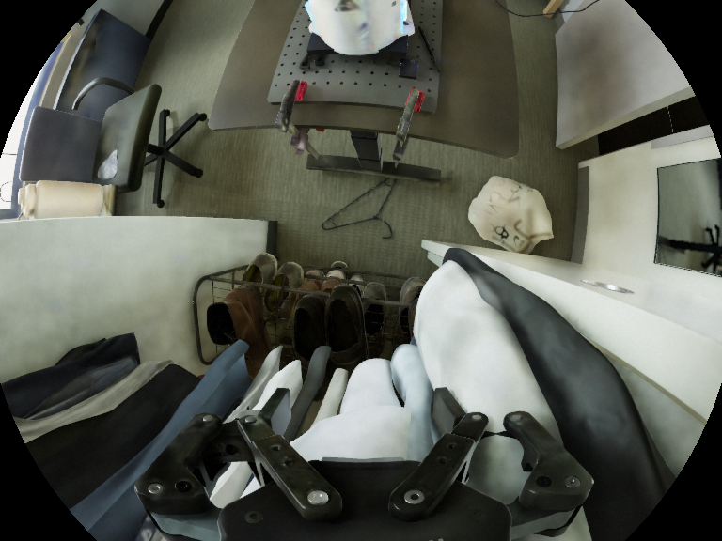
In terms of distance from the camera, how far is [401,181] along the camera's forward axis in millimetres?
1100

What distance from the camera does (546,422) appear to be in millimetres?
90

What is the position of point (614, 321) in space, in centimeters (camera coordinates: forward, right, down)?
(11.0, 16.6, 3.4)

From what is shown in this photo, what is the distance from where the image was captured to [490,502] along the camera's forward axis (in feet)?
0.154

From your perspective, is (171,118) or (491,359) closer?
(491,359)

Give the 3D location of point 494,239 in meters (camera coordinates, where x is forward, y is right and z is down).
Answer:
(1.011, 0.574, -0.135)

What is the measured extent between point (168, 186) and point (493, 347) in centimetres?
174.1

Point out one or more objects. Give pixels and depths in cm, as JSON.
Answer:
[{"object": "wire shoe rack", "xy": [195, 308], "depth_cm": 62.4}, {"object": "brown shoe", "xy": [246, 319], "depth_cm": 56.3}, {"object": "dark shirt", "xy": [128, 347], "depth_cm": 34.2}, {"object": "white hanging shirt", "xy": [447, 304], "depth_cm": 21.2}]

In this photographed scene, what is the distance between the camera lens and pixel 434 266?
1141mm

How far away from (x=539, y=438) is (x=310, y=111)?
503 mm

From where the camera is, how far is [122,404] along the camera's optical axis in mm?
177

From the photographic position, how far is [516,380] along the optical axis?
0.391 ft

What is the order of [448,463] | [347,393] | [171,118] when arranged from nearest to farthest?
1. [448,463]
2. [347,393]
3. [171,118]

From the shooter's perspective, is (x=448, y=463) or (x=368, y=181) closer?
(x=448, y=463)

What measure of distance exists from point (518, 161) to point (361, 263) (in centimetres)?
91.7

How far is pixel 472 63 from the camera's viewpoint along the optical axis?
350 millimetres

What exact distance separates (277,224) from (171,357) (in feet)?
2.611

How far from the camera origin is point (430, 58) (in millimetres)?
351
